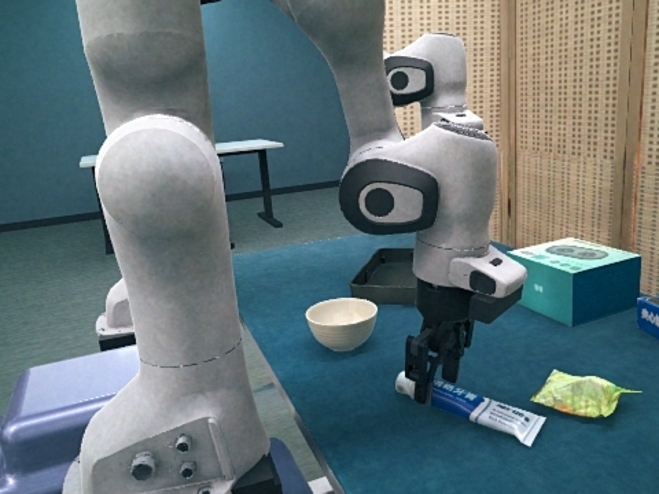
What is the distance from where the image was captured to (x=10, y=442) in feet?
2.462

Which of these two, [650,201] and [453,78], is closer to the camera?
[453,78]

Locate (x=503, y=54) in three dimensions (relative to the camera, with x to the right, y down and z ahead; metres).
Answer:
(0.540, -0.600, 1.749)

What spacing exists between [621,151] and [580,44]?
1.031 ft

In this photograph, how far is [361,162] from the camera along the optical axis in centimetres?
62.1

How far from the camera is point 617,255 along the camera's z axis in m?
0.989

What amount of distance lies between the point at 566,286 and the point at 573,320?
6.0 cm

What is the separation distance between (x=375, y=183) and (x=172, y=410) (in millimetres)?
316

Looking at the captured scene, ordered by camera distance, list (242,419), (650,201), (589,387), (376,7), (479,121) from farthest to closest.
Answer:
1. (650,201)
2. (479,121)
3. (589,387)
4. (242,419)
5. (376,7)

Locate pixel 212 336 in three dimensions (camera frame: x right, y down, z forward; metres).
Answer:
(-0.120, 0.092, 0.592)

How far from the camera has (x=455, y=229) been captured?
0.627 m

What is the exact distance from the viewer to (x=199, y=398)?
59.7 cm

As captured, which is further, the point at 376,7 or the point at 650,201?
the point at 650,201

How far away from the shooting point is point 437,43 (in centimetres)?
100.8

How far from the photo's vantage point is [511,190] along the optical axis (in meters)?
1.855

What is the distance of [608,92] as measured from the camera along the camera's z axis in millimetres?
1386

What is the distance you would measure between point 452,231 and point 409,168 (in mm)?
86

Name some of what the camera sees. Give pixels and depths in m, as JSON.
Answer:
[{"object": "yellow snack bag", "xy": [591, 391], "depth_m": 0.689}, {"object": "white bowl", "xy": [343, 328], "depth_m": 0.890}]
